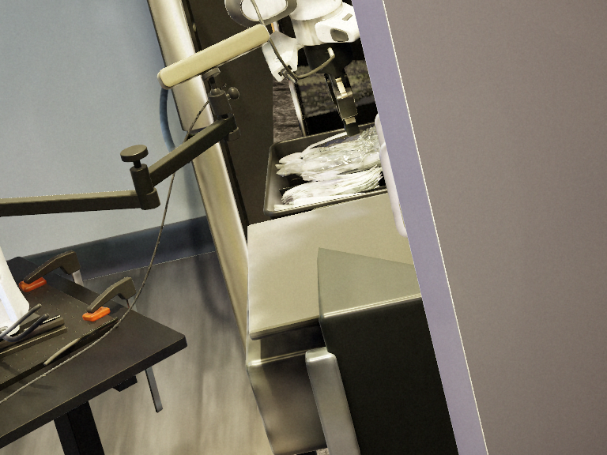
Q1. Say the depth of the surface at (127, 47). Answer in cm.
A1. Roughly 546 cm

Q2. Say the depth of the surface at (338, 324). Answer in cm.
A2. Roughly 239 cm

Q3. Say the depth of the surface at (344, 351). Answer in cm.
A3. Roughly 241 cm

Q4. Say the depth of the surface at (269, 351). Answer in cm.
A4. Roughly 246 cm

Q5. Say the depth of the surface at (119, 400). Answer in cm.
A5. Roughly 505 cm

